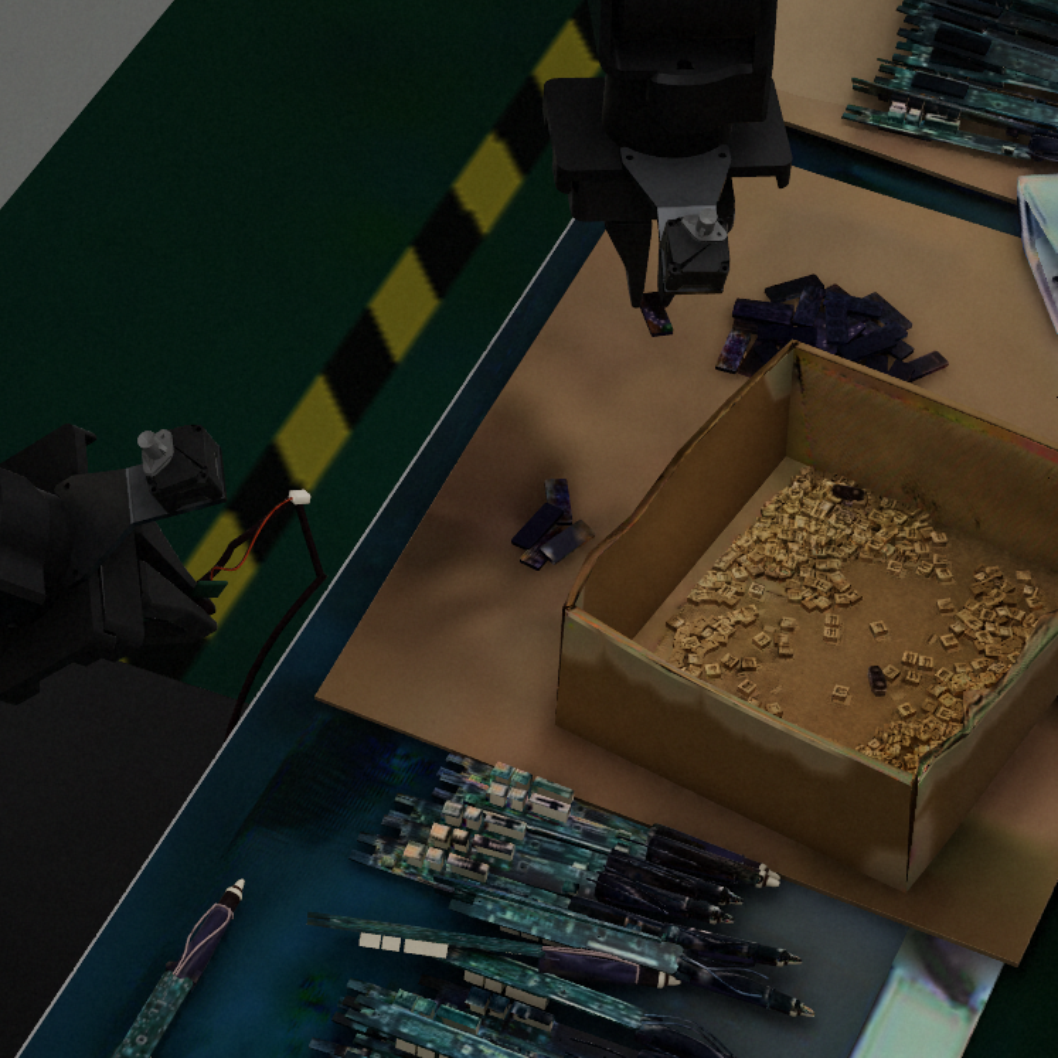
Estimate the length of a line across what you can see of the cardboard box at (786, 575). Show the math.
Physical size ≈ 19.3 cm
Endpoints: (638, 504), (1052, 702)
Apparent size = √((1052 - 638)² + (702 - 504)²) = 459 px
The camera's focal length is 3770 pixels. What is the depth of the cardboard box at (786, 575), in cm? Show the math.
Depth = focal length × physical size / apparent size = 3770 × 19.3 / 459 = 158.5 cm
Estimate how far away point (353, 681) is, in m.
1.62
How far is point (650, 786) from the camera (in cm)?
158.5
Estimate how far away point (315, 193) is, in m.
2.98
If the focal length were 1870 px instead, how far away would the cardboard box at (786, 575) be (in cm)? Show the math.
Depth = focal length × physical size / apparent size = 1870 × 19.3 / 459 = 78.6 cm
